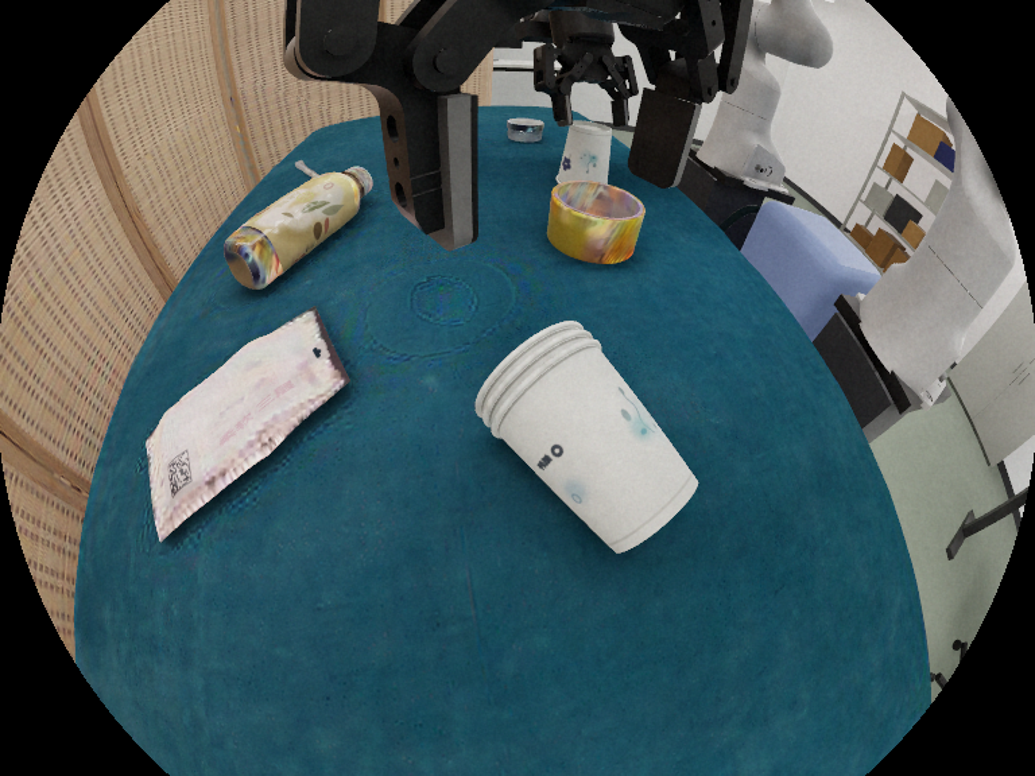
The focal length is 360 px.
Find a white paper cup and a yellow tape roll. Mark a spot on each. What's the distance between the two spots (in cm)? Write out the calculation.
White paper cup: pixel (636, 461), depth ≈ 14.0 cm
Yellow tape roll: pixel (589, 228), depth ≈ 28.4 cm
Difference in the image plane ≈ 16.8 cm
Depth difference = 28.4 - 14.0 = 14.4 cm
Distance = √(difference in the image plane² + depth difference²) = √(16.8² + 14.4²) = 22.1 cm
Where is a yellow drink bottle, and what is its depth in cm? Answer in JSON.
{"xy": [305, 227], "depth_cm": 28.1}
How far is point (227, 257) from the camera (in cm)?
25.0
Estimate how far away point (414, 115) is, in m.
0.05
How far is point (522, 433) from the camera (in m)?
0.16
